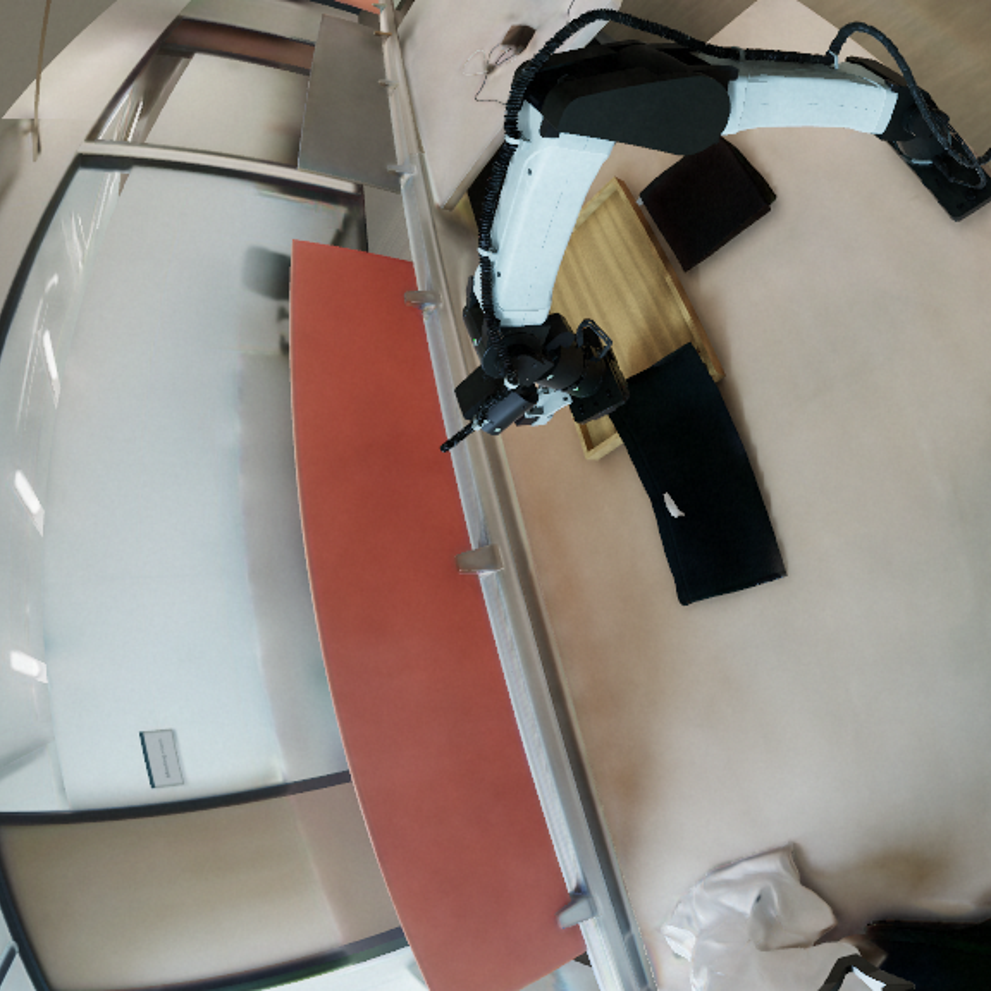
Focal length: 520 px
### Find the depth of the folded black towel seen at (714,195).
Close to 23.4in.

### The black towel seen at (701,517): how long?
around 12.0in

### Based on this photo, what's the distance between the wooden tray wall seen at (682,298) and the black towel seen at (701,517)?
Straight line: 11.4in.

